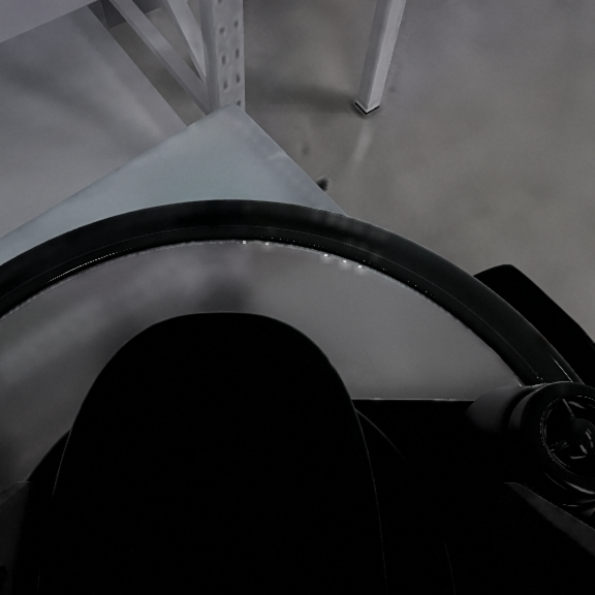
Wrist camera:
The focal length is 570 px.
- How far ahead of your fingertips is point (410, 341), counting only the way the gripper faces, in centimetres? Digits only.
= 6.0
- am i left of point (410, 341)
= yes
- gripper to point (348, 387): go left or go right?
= right
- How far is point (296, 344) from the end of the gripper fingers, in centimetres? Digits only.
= 3.2
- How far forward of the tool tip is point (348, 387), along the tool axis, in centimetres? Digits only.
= 4.7
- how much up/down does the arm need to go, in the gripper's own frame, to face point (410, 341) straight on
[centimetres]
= up by 0.5
